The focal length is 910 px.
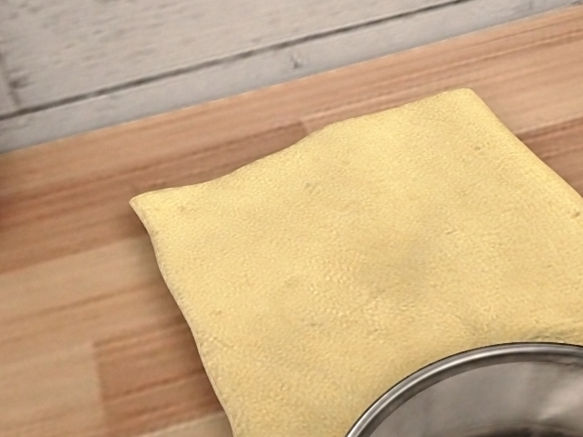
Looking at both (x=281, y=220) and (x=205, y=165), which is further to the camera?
(x=205, y=165)

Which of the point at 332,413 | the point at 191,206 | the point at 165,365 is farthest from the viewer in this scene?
the point at 191,206

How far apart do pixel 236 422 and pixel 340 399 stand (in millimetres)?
24

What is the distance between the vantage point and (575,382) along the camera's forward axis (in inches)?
7.25

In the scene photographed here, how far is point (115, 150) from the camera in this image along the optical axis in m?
0.28

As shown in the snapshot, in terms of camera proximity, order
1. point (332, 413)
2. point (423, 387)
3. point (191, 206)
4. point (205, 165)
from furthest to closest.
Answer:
1. point (205, 165)
2. point (191, 206)
3. point (332, 413)
4. point (423, 387)

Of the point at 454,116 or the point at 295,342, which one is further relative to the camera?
the point at 454,116

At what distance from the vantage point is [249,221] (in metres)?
0.24

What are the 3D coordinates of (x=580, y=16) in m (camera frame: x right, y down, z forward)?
(0.096, -0.067, 0.304)

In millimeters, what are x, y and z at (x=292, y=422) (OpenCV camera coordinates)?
(0, 45, 202)

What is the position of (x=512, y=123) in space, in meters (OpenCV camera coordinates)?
(0.066, -0.028, 0.273)

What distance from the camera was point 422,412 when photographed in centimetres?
17.9

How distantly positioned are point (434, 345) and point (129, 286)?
0.08 metres

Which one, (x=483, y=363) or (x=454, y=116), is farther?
(x=454, y=116)

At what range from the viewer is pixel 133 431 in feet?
0.71

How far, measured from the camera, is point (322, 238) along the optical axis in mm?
236

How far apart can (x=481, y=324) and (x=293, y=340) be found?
0.145 feet

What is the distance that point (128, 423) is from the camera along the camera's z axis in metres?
0.22

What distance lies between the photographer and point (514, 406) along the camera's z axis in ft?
0.62

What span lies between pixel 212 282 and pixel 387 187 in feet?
0.18

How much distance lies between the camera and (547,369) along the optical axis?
0.18 metres

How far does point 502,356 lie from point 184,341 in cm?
8.6
